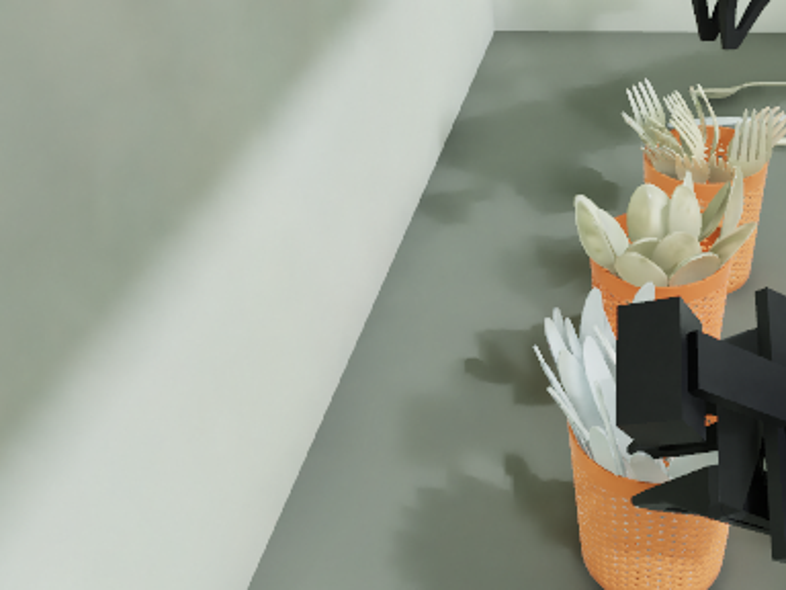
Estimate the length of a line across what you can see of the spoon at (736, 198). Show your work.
Real size ~ 3.8 cm
Opposite edges: (728, 233), (742, 175)
Size in pixels = sqrt((742 - 728)**2 + (233 - 175)**2) = 60 px
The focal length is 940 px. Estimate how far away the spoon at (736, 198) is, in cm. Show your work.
Depth = focal length * real size / size in pixels = 940 * 3.8 / 60 = 59.5 cm
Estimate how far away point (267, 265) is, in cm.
56.4
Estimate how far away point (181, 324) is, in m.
0.47
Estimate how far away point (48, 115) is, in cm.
36.1
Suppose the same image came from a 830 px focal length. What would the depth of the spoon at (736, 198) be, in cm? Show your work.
Depth = focal length * real size / size in pixels = 830 * 3.8 / 60 = 52.6 cm
